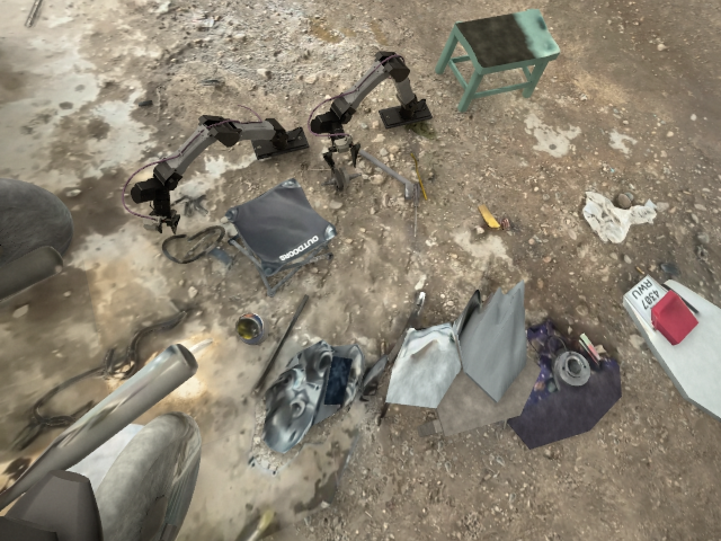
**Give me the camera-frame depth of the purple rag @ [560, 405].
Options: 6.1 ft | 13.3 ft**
6.1 ft

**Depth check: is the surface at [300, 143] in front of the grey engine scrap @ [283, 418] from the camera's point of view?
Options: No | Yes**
No

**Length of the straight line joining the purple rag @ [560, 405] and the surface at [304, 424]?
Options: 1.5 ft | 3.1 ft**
3.1 ft

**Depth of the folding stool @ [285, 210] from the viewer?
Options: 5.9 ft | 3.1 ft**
5.9 ft

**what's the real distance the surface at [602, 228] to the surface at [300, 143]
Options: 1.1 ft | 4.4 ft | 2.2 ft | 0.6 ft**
4.4 ft

